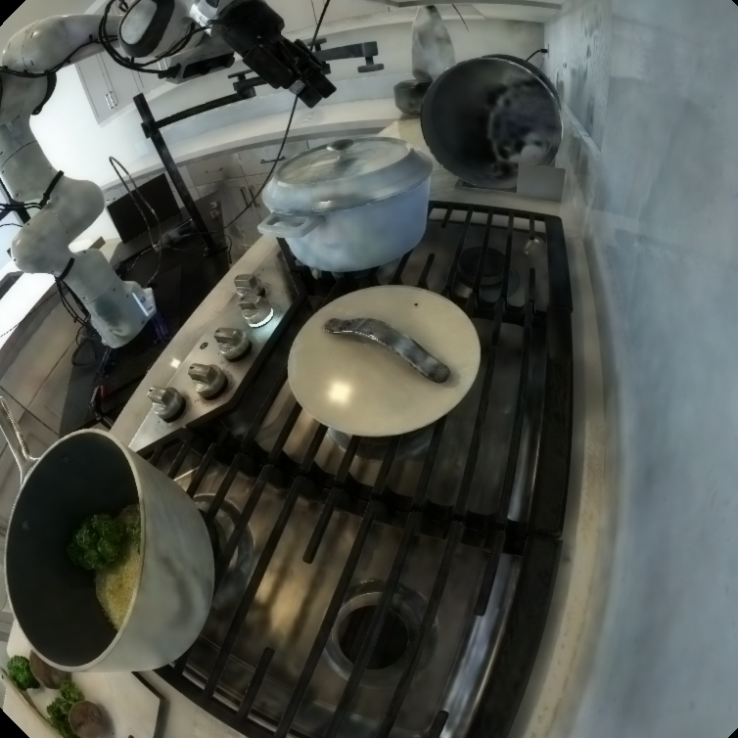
**Question:** How much distance separates the camera from the saucepan at (x=55, y=587)? (Unit: m) A rough figure will do.
**Answer:** Somewhere near 0.19 meters.

**Question:** Relative to the camera, is the dutch oven at (x=367, y=225) farther off than the point at (x=437, y=548)? Reply YES or NO.
**Answer:** YES

**Question:** What's the distance to the point at (x=298, y=322) from the camera position? (Unit: m) A rough figure will do.
**Answer:** Approximately 0.49 meters.

